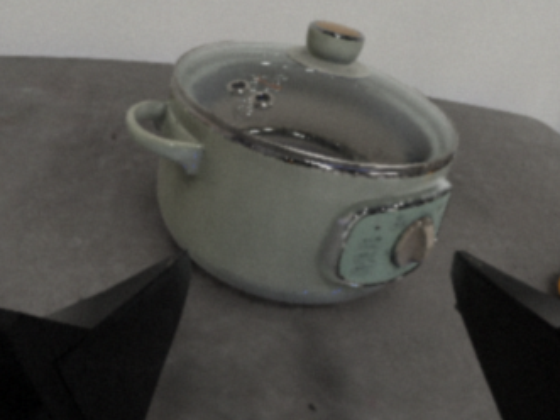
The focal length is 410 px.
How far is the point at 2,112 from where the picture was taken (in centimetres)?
44.8

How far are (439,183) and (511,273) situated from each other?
0.209 m

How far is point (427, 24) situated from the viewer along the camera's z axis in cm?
74.9

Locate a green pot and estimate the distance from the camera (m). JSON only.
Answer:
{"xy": [286, 239], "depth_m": 0.257}

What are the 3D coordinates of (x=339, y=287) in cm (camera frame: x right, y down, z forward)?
(4.1, 5.4, 28.4)

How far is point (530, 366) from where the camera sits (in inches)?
3.22

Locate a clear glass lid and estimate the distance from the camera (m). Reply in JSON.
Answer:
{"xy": [381, 117], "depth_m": 0.261}

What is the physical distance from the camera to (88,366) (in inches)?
3.12

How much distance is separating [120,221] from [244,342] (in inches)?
6.29

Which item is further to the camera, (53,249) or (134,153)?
(134,153)

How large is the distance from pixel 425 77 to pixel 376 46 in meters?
0.151

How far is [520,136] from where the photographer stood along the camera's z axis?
800 mm

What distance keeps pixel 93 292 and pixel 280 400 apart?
0.156 m

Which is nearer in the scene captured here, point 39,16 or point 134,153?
point 134,153

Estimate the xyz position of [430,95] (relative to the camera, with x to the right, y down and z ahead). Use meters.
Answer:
(0.341, -0.258, 0.865)

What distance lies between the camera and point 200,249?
28.9 cm

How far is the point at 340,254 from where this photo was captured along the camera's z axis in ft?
0.827

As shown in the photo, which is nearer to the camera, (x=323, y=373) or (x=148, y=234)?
(x=323, y=373)

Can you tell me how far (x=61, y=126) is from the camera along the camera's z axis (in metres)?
0.454
